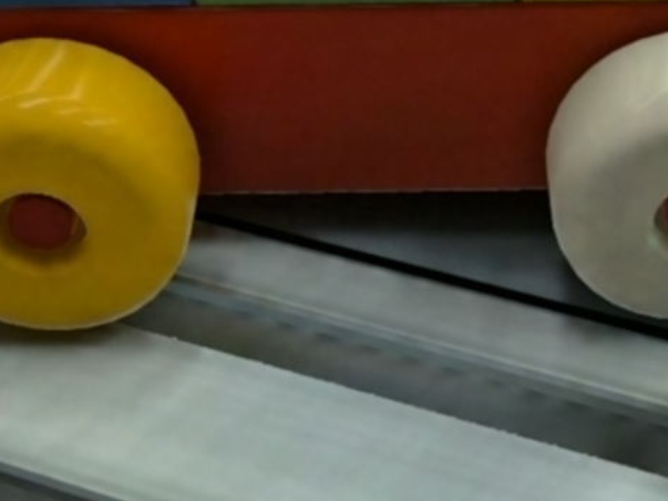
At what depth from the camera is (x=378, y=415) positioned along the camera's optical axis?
15.3 cm

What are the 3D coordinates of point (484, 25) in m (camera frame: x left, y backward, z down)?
(-0.015, -0.155, -0.022)

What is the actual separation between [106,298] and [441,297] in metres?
0.035

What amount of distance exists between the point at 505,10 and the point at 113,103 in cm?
3.9

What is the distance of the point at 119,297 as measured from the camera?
6.21 inches

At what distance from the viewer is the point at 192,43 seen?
15.8cm

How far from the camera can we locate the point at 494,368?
0.158m

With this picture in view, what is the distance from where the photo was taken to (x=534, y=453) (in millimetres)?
148

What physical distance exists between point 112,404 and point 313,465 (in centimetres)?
2.2

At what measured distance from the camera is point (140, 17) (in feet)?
0.513

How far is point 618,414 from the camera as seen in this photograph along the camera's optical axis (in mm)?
159

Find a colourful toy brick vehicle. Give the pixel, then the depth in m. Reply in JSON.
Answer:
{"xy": [665, 169], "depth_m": 0.145}

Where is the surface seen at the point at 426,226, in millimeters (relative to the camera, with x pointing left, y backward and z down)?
(-10, -175, -3)

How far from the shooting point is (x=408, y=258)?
0.170 m

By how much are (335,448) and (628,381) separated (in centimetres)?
3.0
